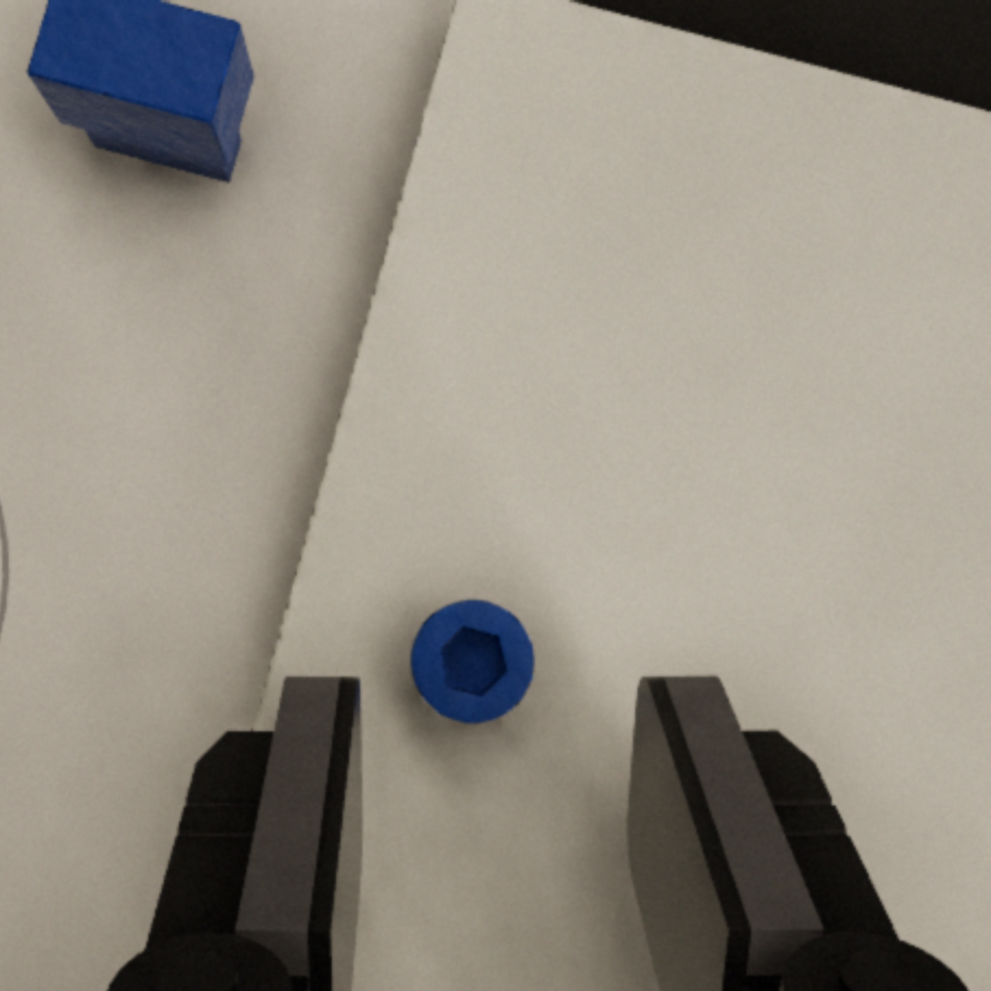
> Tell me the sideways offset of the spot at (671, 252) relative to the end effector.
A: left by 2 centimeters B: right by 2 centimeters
B
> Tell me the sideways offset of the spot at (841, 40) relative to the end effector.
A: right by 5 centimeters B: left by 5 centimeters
A
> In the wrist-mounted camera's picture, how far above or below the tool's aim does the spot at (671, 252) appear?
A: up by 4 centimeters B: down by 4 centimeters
A
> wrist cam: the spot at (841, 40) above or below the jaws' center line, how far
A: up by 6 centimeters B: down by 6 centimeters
A
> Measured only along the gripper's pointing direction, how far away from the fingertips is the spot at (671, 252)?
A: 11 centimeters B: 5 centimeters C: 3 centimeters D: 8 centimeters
B
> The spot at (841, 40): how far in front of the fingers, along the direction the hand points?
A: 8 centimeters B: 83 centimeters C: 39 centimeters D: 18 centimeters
A
